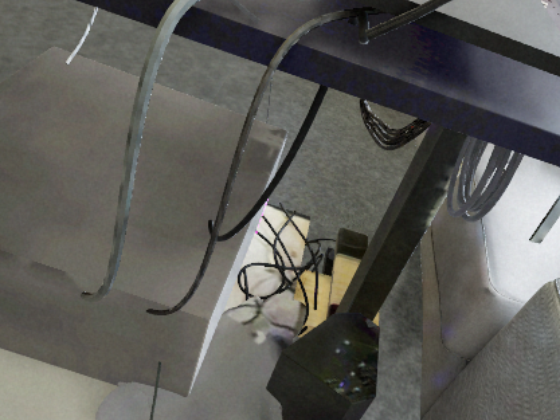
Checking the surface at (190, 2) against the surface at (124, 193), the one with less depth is the surface at (190, 2).
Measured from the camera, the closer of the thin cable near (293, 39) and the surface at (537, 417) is the thin cable near (293, 39).
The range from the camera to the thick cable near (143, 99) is 394 mm.
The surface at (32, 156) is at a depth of 834 mm.
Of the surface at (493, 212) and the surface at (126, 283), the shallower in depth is the surface at (126, 283).
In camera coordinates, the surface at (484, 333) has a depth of 801 mm.
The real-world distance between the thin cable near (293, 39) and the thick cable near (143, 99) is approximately 114 mm.
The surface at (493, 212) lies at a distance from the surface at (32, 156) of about 739 mm.
